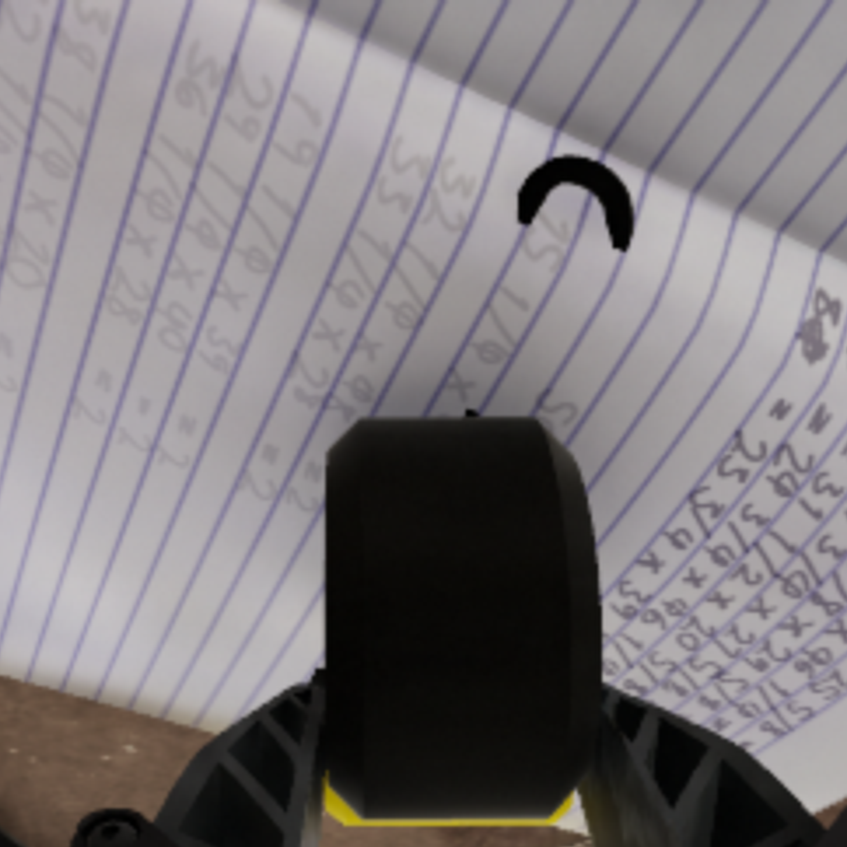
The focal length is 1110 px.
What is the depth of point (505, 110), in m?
0.149
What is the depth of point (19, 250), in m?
0.159
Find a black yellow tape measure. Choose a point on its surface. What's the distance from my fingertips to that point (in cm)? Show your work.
Where the fingertips would meet: pixel (442, 636), depth ≈ 17.6 cm
Black yellow tape measure: pixel (435, 642), depth ≈ 13.8 cm
Forward = object depth - fingertip depth = 13.8 - 17.6 = -3.8 cm
Right of the fingertips ≈ -0.4 cm
Down from the fingertips ≈ -0.4 cm
Distance = sqrt(forward^2 + right^2 + down^2) = sqrt((-3.8)^2 + (-0.4)^2 + (-0.4)^2) = 3.8 cm
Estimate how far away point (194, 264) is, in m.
0.157
